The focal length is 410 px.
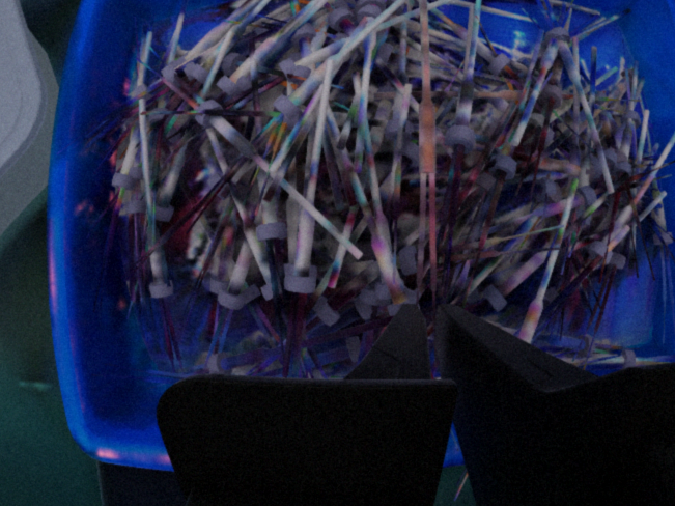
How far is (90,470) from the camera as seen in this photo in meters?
0.169

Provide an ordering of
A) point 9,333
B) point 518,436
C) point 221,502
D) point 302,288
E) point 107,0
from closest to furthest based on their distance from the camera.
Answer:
1. point 221,502
2. point 518,436
3. point 302,288
4. point 107,0
5. point 9,333

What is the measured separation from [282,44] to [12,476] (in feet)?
0.912

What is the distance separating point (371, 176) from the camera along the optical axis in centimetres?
12.5

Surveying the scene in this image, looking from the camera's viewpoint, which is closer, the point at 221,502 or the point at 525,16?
the point at 221,502

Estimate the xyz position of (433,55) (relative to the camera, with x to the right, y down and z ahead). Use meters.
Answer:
(0.034, -0.072, 0.136)

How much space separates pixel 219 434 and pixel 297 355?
89 mm

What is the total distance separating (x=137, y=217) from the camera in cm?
14.1

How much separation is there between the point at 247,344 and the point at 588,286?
0.143 meters

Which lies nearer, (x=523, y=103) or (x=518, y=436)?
(x=518, y=436)

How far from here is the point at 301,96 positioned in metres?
0.123

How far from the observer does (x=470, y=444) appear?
77 mm

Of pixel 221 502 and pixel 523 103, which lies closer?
pixel 221 502

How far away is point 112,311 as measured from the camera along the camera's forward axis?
0.149 metres

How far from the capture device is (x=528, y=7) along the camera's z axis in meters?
0.154

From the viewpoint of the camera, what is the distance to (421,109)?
0.353 feet

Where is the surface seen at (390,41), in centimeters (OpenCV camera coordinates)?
(1.9, -8.2, 14.4)

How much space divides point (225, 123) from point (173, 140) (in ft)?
0.113

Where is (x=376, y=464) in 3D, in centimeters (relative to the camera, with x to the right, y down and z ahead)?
(0.4, 2.1, 3.6)

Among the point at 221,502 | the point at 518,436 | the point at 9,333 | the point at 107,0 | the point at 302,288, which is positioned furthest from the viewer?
the point at 9,333

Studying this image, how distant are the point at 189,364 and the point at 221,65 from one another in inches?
4.77

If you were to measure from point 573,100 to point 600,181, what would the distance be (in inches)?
1.31

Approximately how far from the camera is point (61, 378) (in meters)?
0.127
